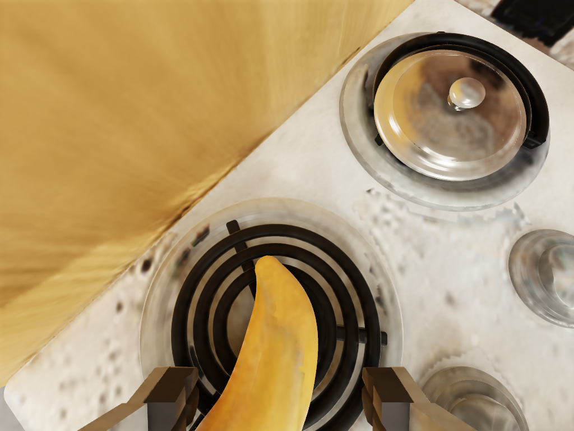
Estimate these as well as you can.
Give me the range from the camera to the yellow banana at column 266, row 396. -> 6.9 centimeters.
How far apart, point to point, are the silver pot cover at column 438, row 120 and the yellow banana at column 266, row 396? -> 14.4 centimeters.
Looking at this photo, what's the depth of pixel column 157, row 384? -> 7.4 centimeters.
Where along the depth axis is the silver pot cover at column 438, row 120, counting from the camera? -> 11.9 centimeters.
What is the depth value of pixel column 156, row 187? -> 9.8 centimeters.
